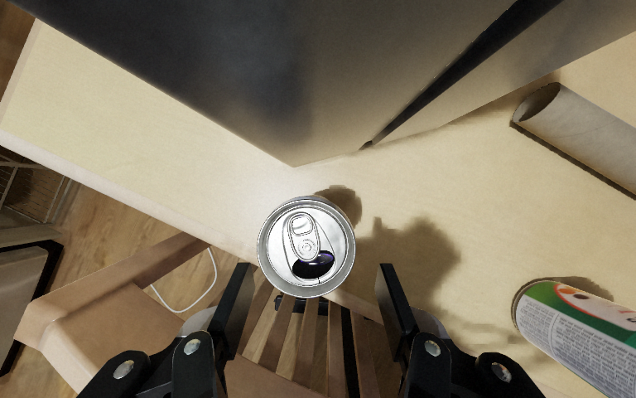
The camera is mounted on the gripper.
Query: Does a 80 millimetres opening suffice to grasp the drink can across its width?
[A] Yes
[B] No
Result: [A]
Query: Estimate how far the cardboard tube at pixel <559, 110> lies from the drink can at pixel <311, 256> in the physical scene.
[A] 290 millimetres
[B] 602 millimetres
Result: [A]
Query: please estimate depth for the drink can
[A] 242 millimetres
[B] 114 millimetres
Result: [B]
